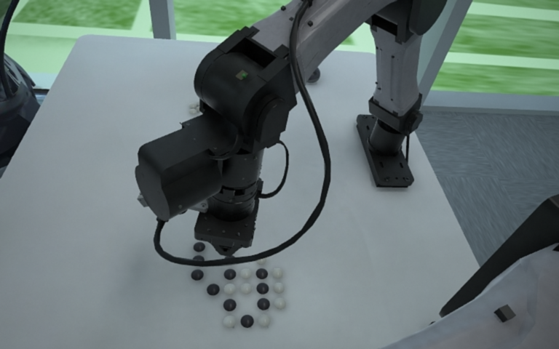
Of the two, the surface at (274, 78) and the surface at (234, 196), the one nearest the camera is the surface at (274, 78).
Seen from the camera, of the surface at (295, 265) and the surface at (142, 147) the further one is the surface at (295, 265).
The surface at (274, 78) and the surface at (142, 147) are 0.13 meters apart.
The estimated distance from the surface at (295, 265) to the surface at (81, 185) is 0.39 meters.
The depth of the surface at (20, 294) is 0.52 meters.
The straight-line distance between the surface at (234, 196) and the surface at (81, 222) is 0.34 meters.
The range from the camera to the surface at (81, 185) is 0.66 meters.
The surface at (81, 222) has a depth from the camera of 0.61 meters.
